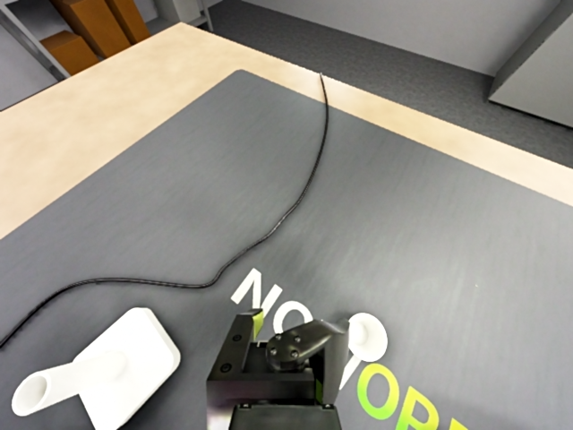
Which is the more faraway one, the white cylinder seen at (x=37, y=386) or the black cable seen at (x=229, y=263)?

black cable

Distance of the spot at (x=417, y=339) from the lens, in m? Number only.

0.192

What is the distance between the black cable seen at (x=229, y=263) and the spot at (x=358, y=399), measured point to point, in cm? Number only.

17.9

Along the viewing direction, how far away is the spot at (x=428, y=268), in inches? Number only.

8.8

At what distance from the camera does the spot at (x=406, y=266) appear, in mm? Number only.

224

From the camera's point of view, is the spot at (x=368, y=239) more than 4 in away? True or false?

true

